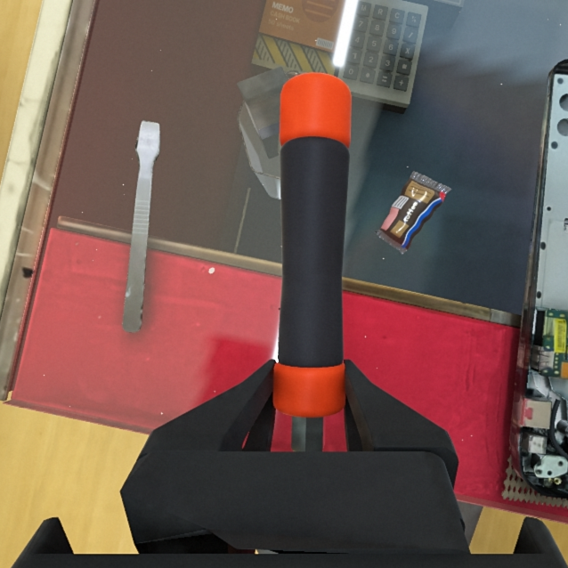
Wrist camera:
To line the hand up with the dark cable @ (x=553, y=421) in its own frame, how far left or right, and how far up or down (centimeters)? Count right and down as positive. 13.1, 5.4
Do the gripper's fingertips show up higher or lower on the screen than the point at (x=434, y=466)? Higher.
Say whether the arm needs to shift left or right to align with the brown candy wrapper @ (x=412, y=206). right
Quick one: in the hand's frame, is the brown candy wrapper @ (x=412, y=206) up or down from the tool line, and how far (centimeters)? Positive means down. -5.2
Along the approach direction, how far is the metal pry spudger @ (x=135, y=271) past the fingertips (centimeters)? 7.0
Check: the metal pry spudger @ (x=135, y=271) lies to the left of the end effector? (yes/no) Yes.
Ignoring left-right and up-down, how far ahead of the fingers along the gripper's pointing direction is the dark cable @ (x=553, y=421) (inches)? 1.0
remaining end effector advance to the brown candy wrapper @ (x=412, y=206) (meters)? 0.078
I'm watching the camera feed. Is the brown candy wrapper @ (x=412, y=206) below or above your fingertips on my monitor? Above.
